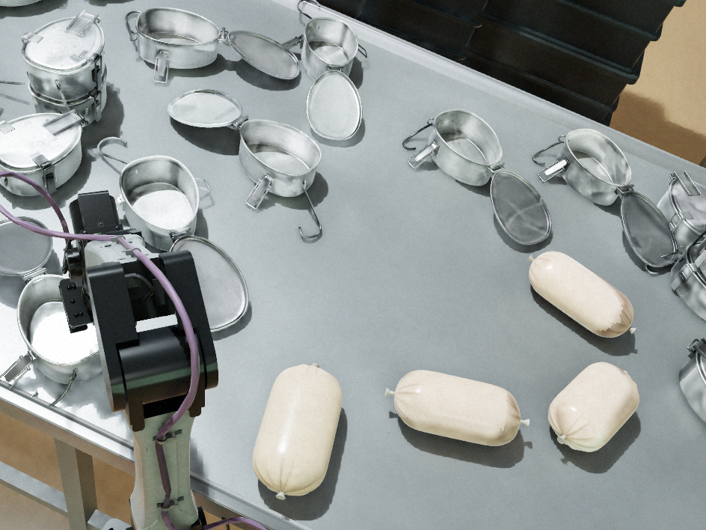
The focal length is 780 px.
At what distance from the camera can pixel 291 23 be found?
1721 millimetres

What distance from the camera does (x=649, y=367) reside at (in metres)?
1.335

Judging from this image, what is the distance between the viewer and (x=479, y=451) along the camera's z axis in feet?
3.829

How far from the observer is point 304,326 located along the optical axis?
1236 millimetres

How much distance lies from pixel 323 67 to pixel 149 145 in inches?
15.65

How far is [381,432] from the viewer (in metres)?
1.151

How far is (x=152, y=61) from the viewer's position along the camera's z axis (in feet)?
5.034

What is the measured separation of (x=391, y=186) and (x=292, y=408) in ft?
1.828

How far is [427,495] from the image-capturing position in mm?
1105

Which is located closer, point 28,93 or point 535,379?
point 535,379

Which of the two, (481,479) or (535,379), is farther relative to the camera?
(535,379)

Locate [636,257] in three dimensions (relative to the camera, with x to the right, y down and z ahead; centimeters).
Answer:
(54.3, -1.5, 149.7)

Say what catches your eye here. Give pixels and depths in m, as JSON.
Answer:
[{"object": "sausage", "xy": [576, 418], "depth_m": 1.157}, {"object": "closed metal container", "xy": [36, 147], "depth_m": 1.266}, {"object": "open metal container", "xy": [165, 29], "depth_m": 1.595}]

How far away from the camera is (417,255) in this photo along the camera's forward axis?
137.9 centimetres

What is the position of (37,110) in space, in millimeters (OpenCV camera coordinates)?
(-560, -275, 1374)

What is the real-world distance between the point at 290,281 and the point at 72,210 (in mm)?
421

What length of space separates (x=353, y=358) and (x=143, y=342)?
0.594m

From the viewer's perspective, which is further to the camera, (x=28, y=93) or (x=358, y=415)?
(x=28, y=93)
